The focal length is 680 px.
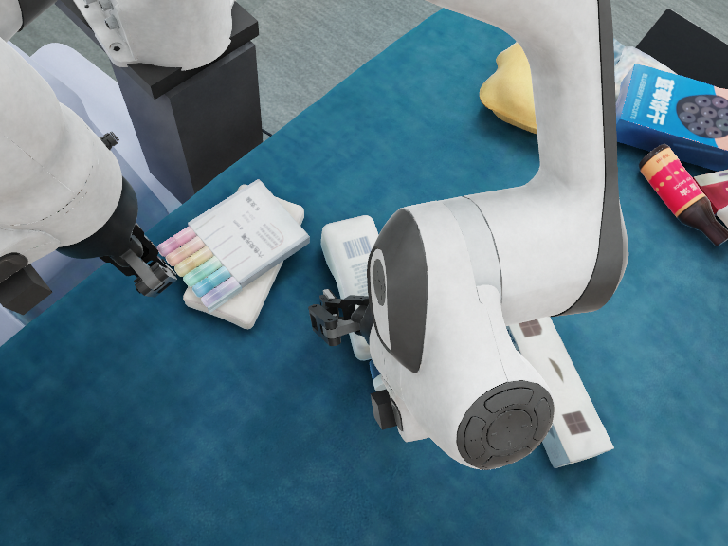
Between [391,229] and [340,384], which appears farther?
[340,384]

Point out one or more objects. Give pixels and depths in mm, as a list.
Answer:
- multicolored highlighter pack [245,245]: 748 mm
- white flat box [247,309]: 734 mm

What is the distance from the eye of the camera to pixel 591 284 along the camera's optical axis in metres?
0.448

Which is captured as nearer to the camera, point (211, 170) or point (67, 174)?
point (67, 174)

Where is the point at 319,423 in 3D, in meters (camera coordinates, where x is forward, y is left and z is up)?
(0.710, 0.046, -0.157)

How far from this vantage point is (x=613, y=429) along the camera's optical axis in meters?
0.732

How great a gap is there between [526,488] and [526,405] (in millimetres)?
323

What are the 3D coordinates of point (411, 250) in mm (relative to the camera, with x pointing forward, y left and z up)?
(424, -30, 14)

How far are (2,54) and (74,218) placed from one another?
0.402 ft

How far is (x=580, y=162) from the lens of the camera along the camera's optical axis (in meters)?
0.428

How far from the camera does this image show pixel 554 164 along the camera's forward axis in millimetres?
452

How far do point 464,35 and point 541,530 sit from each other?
2.176 ft

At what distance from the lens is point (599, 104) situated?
0.409 meters

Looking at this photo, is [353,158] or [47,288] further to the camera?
[353,158]

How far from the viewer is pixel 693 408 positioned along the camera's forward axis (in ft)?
2.463

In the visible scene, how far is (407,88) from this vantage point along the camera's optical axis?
2.973 feet

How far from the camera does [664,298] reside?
2.648ft

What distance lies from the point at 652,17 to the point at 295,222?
5.932 ft
